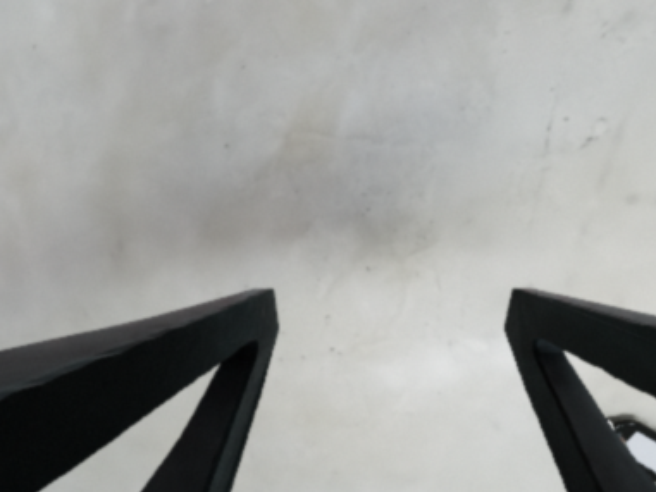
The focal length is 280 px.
If I'm looking through this camera, how far away is pixel (520, 310)?
a. 113 mm
b. 64 mm
b

Pixel (305, 482) is how far from the camera?
a. 178 mm
b. 82 mm
c. 17 mm
d. 38 mm
a

Determine whether pixel (500, 460) is positioned farther from the camera than pixel (603, 43).
a. Yes
b. No
a

Note to self: check how much farther pixel (119, 49) is from the camera than pixel (319, 92).
a. 72 mm
b. 50 mm
b

Could you estimate how far pixel (226, 50) is from the camera?
a. 183 mm
b. 93 mm
a

Can you measure pixel (603, 43) to pixel (226, 50)?
a. 195 mm
b. 105 mm
a

